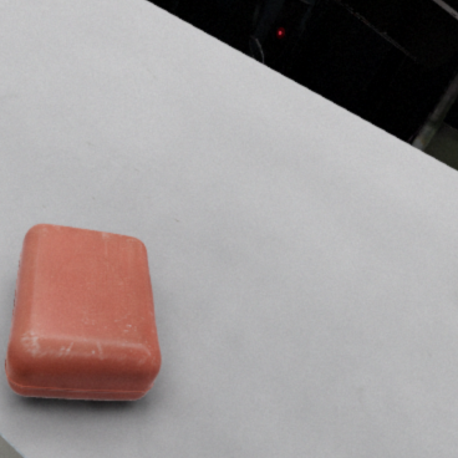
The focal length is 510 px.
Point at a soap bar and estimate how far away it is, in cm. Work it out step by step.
Pixel: (74, 299)
Endpoints: (13, 306), (156, 326)
Size in pixels = sqrt((156 - 13)^2 + (326 - 306)^2) = 144 px
Real size ≈ 5.2 cm
Depth = focal length * real size / size in pixels = 510 * 5.2 / 144 = 18.4 cm
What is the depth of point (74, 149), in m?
0.33
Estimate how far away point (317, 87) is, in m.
2.01
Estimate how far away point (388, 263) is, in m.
0.34
